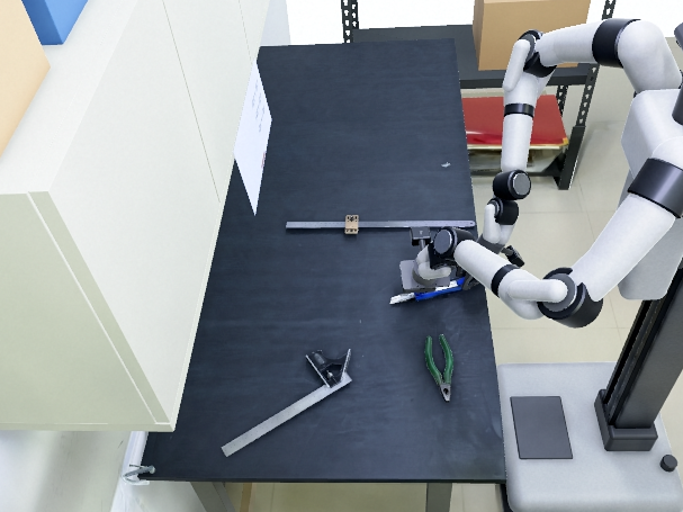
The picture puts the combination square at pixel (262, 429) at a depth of 1.4 m.
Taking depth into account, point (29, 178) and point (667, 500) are 1.9 m apart.
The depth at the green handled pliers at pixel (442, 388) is 1.4 m.
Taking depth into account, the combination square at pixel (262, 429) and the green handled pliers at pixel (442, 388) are 0.4 m apart.
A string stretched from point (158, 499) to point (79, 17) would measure 1.2 m.
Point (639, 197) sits 1.1 m from the camera.
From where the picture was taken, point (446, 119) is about 2.0 m away.
